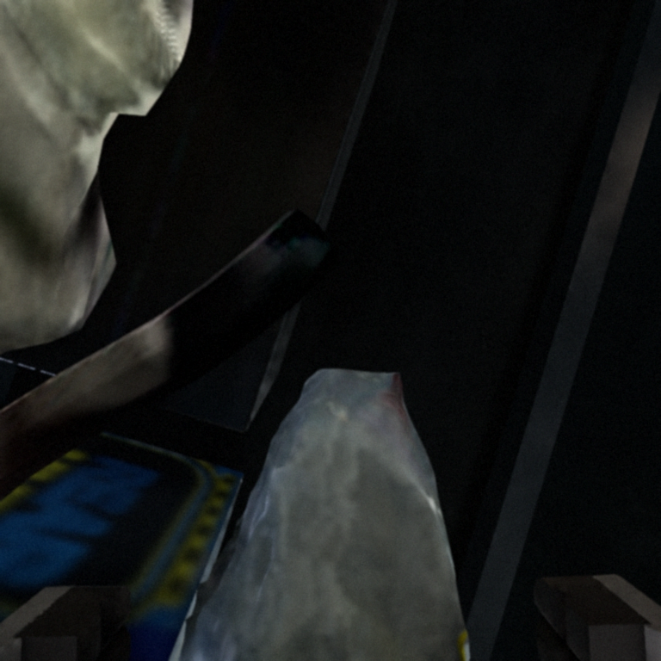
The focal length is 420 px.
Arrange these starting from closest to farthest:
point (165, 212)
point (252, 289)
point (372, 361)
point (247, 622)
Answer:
1. point (252, 289)
2. point (247, 622)
3. point (165, 212)
4. point (372, 361)

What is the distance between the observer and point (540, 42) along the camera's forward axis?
0.286m

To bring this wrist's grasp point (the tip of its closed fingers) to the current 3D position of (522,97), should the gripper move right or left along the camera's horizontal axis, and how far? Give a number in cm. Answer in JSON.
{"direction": "right", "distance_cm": 13.1}

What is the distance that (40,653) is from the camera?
0.063 metres

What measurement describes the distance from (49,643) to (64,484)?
9.6 centimetres

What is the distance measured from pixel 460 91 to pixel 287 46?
23.1 centimetres

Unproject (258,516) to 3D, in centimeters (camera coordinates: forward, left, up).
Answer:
(10.1, 1.7, -4.5)

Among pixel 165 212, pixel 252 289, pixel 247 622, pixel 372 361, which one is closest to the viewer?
pixel 252 289

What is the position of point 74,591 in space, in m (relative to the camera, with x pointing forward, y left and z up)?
(0.075, 0.046, -0.047)

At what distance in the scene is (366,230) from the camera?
0.906 feet

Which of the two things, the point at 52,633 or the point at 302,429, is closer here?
the point at 52,633

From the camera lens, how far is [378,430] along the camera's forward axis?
0.337 feet

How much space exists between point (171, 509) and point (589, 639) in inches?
5.20

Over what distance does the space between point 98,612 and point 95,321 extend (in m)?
0.056

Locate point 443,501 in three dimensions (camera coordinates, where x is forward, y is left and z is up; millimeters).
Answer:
(279, -76, -115)

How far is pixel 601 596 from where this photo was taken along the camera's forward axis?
71mm

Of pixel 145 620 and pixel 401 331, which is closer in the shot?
pixel 145 620

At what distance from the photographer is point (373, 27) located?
98 mm

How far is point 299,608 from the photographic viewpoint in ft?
0.219

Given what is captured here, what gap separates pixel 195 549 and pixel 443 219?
23.8cm

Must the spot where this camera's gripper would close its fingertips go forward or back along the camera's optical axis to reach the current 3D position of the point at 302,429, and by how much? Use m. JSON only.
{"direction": "forward", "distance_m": 0.025}

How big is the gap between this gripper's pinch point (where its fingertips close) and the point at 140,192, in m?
0.098

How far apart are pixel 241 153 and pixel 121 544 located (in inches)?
4.56

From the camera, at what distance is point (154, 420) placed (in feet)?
0.872

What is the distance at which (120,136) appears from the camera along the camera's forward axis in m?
0.094

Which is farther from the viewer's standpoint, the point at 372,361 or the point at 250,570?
the point at 372,361

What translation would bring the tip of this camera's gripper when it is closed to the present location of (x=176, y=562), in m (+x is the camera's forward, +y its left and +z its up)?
(0.042, 0.046, -0.013)
